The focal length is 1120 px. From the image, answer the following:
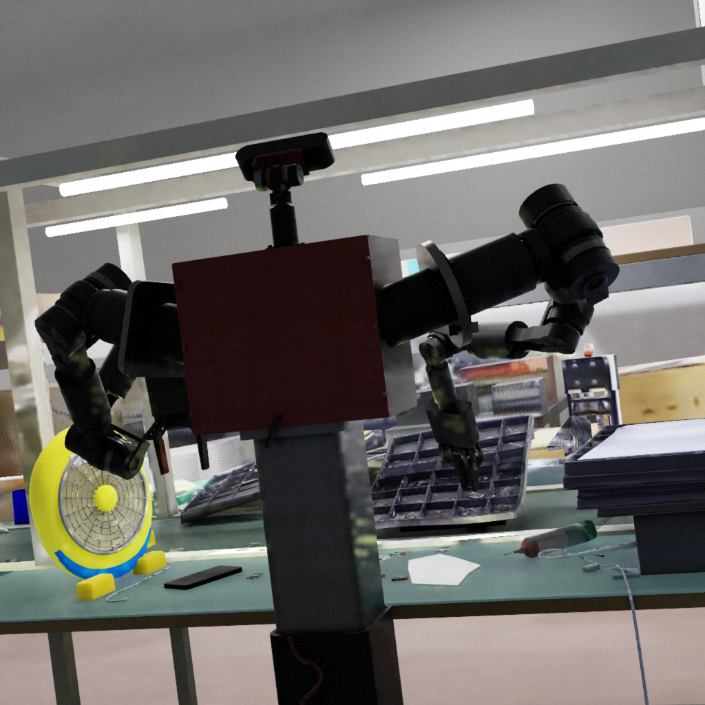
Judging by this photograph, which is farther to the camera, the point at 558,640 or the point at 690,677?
the point at 558,640

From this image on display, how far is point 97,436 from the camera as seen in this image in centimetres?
209.8

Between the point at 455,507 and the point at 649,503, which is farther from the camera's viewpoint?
the point at 455,507

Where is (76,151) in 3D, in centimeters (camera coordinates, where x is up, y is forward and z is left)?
(42.5, 236.4, 58.4)

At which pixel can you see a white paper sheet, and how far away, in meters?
[445,564], 2.115 meters

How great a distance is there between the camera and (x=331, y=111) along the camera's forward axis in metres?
2.190

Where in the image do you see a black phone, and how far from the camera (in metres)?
(202, 575), 2.249 metres

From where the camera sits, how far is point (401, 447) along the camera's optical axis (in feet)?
9.322

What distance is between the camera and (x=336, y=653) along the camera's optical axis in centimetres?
165.9

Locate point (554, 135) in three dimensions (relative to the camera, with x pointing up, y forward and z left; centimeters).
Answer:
(51.4, 265.9, -48.0)

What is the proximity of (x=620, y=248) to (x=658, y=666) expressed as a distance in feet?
6.047

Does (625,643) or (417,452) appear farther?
(625,643)

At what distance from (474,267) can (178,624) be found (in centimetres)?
86.3

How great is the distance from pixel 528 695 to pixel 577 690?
0.156m

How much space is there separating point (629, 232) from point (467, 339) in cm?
87.8

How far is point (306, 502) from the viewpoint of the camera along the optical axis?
5.478ft

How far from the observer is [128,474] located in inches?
84.19

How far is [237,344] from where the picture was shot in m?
1.673

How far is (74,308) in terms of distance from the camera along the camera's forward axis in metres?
1.900
